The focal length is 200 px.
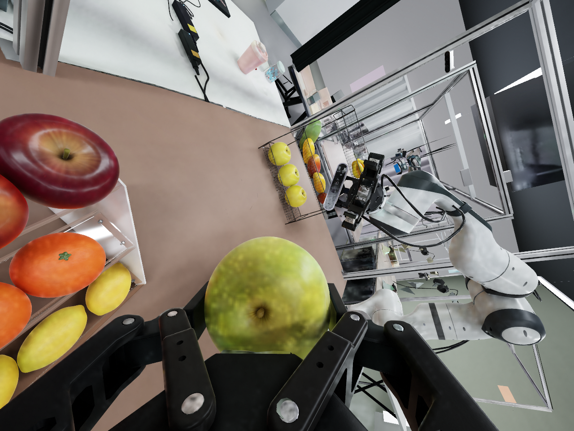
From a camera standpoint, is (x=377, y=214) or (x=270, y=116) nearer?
(x=377, y=214)

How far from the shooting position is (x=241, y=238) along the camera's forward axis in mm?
706

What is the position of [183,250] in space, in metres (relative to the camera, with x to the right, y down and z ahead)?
(-0.272, 0.092, 0.518)

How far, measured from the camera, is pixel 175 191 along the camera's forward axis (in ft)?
1.779

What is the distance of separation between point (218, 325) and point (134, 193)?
48.4 centimetres

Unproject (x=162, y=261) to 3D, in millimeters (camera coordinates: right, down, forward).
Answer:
(-296, 110, 468)

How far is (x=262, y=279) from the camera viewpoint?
10.6cm

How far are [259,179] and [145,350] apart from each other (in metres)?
0.844

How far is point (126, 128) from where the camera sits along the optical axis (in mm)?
479

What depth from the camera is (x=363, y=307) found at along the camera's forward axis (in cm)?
79.2

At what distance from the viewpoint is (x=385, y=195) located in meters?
0.479

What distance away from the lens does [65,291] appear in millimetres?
229

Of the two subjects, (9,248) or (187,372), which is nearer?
(187,372)

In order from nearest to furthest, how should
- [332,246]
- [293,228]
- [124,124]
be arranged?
[124,124] < [293,228] < [332,246]

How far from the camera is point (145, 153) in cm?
50.1

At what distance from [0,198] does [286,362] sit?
22.8 cm

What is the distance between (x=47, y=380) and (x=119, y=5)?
2.971 feet
